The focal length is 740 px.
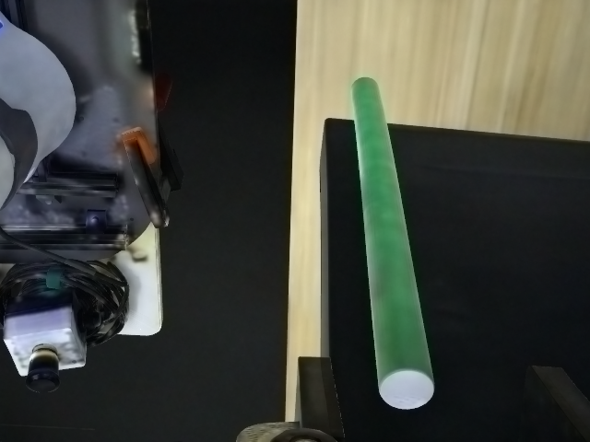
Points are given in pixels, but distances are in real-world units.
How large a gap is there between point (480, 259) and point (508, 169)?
8.5 cm

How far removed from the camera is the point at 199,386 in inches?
79.18

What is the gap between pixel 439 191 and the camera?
0.323m

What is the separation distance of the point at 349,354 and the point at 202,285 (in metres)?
1.628

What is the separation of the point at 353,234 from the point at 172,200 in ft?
4.748

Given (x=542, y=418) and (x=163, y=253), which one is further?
(x=163, y=253)

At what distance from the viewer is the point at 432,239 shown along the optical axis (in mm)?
287

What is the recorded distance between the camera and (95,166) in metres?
0.792

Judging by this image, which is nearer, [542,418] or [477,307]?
[542,418]

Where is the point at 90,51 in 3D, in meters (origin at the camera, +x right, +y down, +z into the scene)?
(-0.201, -0.167, 0.725)

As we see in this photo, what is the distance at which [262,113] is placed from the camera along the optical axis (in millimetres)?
1584

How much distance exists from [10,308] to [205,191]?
0.883m

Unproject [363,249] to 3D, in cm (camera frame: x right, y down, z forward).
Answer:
(2.6, 1.0, 27.7)

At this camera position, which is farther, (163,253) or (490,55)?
(163,253)

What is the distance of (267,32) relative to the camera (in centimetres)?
149.1

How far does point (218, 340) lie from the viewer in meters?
1.923

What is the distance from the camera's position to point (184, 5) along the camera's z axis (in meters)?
1.462
